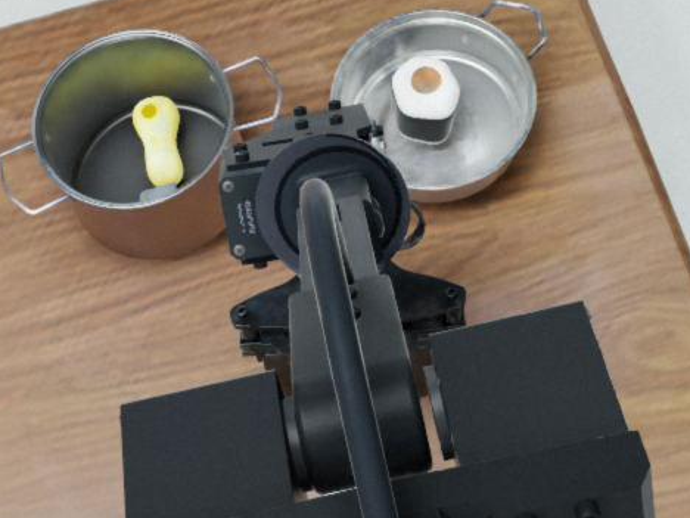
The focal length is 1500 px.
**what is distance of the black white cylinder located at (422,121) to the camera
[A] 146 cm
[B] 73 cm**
[B]

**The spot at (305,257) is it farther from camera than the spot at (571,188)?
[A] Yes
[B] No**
[B]

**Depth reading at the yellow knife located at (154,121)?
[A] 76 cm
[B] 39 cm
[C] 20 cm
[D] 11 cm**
[A]

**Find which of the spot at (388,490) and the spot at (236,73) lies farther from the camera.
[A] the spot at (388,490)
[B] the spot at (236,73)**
[B]

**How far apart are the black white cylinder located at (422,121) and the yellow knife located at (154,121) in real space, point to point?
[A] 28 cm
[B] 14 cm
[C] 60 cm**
[B]

